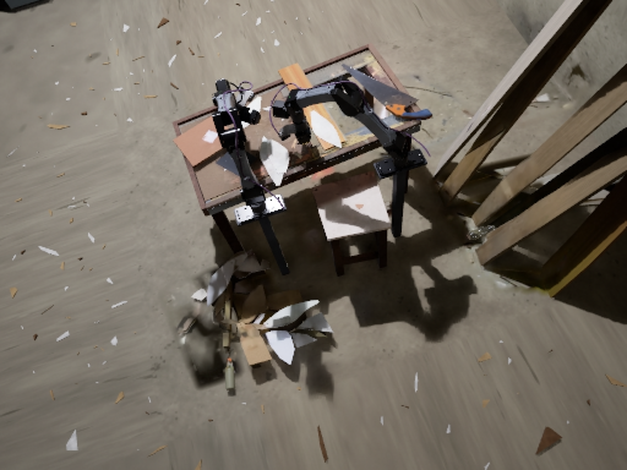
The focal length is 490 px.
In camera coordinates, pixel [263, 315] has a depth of 2.37 meters.
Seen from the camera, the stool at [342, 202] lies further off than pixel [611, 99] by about 0.50 meters.
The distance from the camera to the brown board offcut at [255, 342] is 2.29 meters.
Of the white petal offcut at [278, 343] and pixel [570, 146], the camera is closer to pixel [570, 146].
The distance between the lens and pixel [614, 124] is 2.55 meters.
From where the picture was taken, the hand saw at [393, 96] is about 2.22 meters away.
